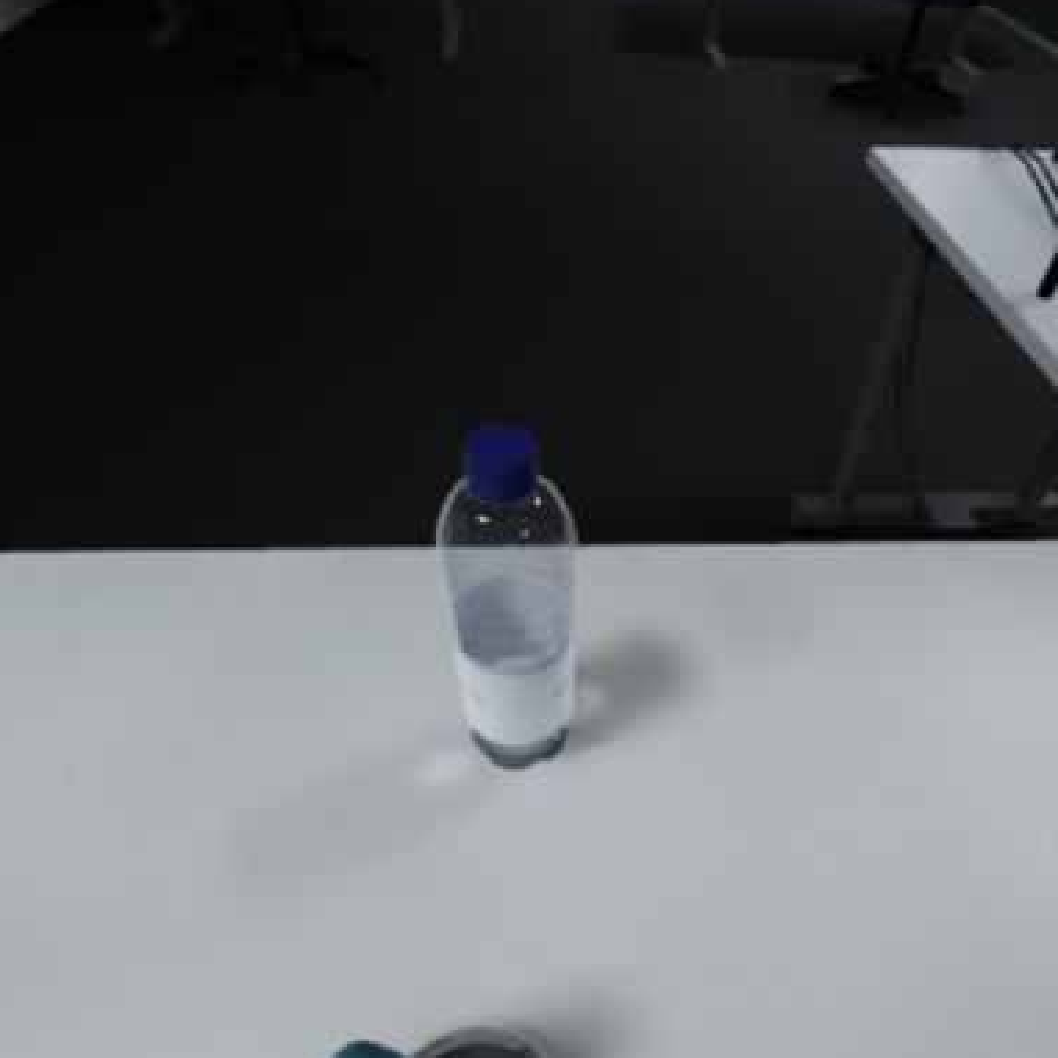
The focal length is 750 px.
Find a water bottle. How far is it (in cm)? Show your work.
Position in the image: (501, 620)
Edges: (450, 622), (574, 622)
Span in the image = 574 − 450 = 124 px
Actual span ≈ 5.8 cm
Depth = focal length × actual span ÷ span in the image = 750 × 5.8 ÷ 124 = 35.1 cm
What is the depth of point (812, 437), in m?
1.911
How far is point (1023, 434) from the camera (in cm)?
196.9
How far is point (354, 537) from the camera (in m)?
1.594
